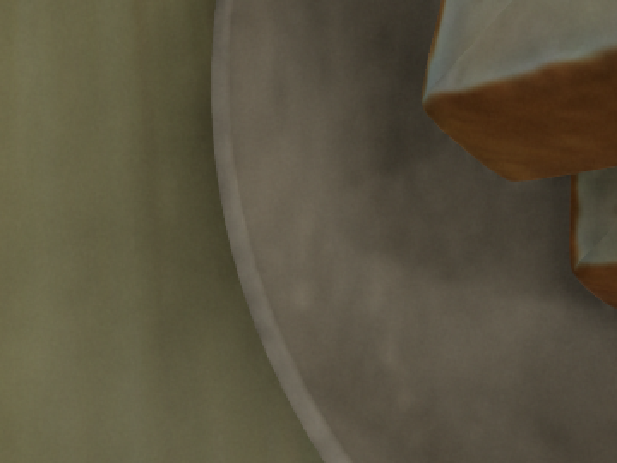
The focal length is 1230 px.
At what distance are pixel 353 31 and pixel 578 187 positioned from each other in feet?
0.185

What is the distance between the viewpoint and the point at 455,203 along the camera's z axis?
7.04 inches

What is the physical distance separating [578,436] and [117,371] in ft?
0.289

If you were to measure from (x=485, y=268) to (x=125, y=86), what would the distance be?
0.305 feet

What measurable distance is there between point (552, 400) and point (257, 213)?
0.156 feet

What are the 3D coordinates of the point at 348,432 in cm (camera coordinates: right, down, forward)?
(0.5, 2.5, 15.3)

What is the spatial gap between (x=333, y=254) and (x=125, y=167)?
67mm

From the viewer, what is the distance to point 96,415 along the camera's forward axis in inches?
8.36

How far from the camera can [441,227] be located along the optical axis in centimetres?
17.8

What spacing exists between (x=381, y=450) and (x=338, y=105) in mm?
58

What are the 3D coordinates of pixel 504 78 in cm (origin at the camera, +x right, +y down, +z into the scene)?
(1.8, -1.4, 11.5)

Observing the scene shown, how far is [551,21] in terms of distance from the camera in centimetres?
11.4

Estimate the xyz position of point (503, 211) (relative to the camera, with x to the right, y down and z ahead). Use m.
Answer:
(0.028, -0.003, 0.176)

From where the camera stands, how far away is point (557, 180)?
17.3 cm

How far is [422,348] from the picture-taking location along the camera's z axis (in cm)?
16.7

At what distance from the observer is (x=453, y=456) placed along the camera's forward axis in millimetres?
156

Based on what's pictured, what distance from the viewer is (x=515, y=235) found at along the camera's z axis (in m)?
0.173

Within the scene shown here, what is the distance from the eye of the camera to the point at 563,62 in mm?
111
